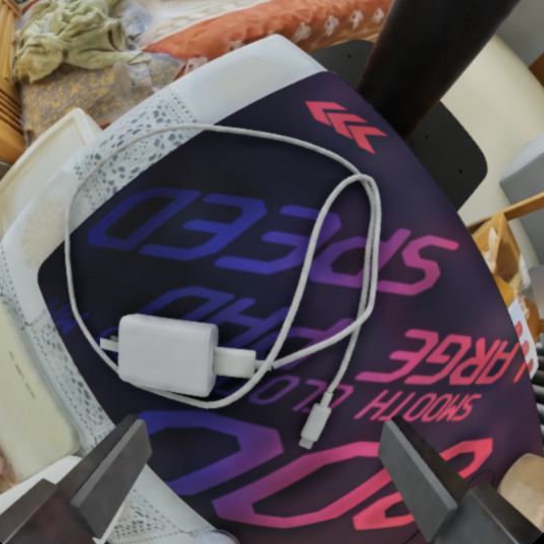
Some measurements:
> Is the spot at pixel (374, 80) more than 0.3 m from where the picture was taken? True or false?
true
> For my depth test, please say which of the white charger plug at (163, 358) and the green crumpled blanket at (97, 43) is the farther object. Reply in plain English.
the green crumpled blanket
> Okay, the spot at pixel (393, 162) versus the white charging cable at (307, 262): which one's closer to the camera? Reply in plain English.
Should be the white charging cable at (307, 262).
> The spot at pixel (231, 214) vs the spot at pixel (391, 91), which is nearer the lens? Reply in plain English.
The spot at pixel (231, 214) is closer.
> Give me the direct distance from the white charging cable at (307, 262) to the spot at pixel (231, 214). Reply in plain English.
Roughly 0.058 m in a straight line.
